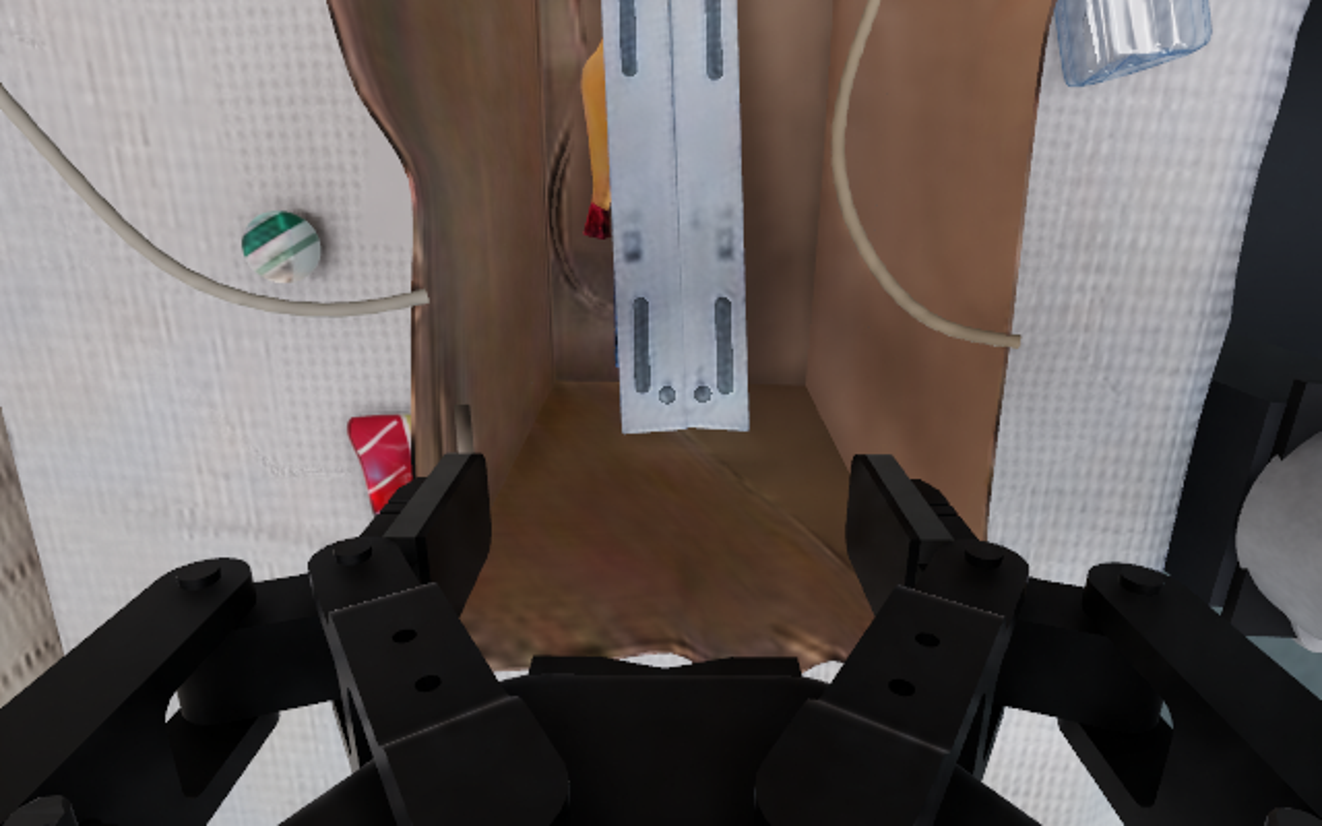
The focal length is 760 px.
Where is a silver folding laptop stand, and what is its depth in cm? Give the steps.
Position in the image: (664, 172)
Edges: (669, 6), (684, 429)
Span in pixels = √((684 - 669)² + (429 - 6)²) = 423 px
True span ≈ 19.7 cm
Depth = focal length · true span / span in pixels = 760 · 19.7 / 423 = 35.4 cm
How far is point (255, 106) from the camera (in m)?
0.41
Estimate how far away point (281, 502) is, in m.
0.48
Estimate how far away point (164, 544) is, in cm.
48.6
